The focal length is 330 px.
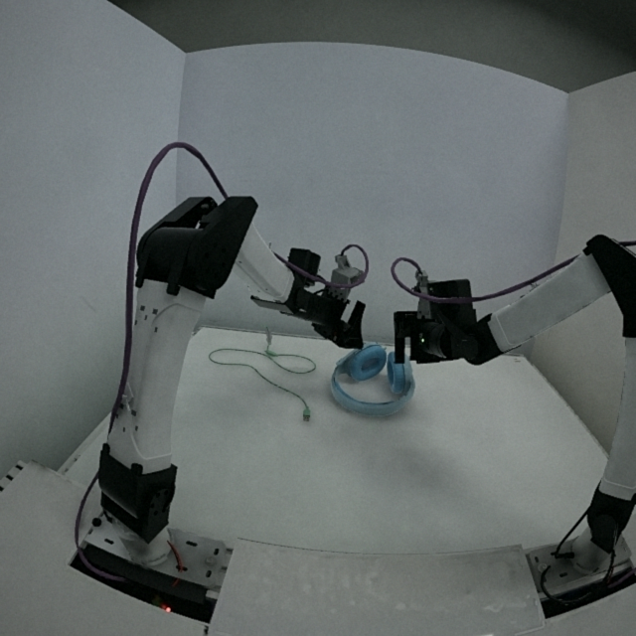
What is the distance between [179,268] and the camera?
0.290 meters

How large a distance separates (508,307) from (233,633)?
20.25 inches

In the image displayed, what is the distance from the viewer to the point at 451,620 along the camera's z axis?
243 millimetres

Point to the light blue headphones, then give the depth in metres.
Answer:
[354,363], 0.769 metres

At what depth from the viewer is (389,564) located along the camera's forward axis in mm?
327

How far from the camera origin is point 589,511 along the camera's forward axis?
10.52 inches

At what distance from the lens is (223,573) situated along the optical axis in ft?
1.025

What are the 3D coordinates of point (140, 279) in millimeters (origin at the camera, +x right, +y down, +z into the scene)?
(-183, -39, 306)

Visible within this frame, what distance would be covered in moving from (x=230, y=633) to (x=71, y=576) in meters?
0.211

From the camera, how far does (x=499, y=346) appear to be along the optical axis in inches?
15.75

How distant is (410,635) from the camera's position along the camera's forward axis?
23.2 cm

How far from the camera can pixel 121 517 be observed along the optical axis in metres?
0.284

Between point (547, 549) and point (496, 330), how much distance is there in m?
0.339

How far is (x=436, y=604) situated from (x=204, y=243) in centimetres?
47.6

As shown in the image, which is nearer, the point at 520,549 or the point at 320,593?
the point at 320,593

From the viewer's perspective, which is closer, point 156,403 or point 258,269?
point 156,403

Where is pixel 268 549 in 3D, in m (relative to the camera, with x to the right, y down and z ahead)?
(-0.062, 0.292, 0.344)

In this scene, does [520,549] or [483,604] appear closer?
[483,604]
